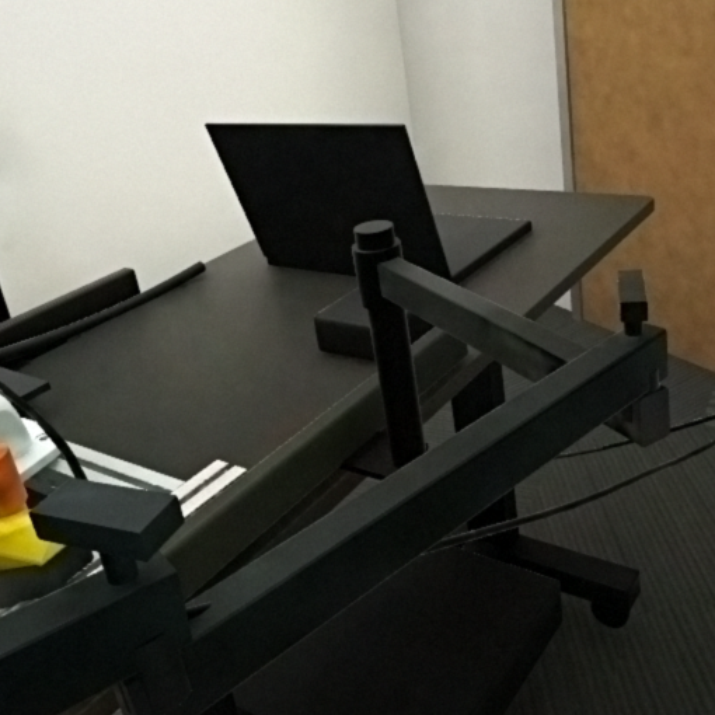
In camera coordinates, the laptop at pixel (x=327, y=187) has a depth of 113.8 cm.
A string stretched from the point at (x=494, y=443) to the laptop at pixel (x=327, y=187) would measure 82.3 cm.
The distance from the camera to the point at (x=607, y=532) comes out to 188.0 cm.
In this image, the depth of the point at (x=575, y=368) is roughly 40.8 cm.
The camera depth at the point at (x=596, y=396) is 40.3 cm.
The camera depth at the point at (x=233, y=143) is 118.5 cm.
The camera is separated from the point at (x=494, y=443) by 36.5 cm.
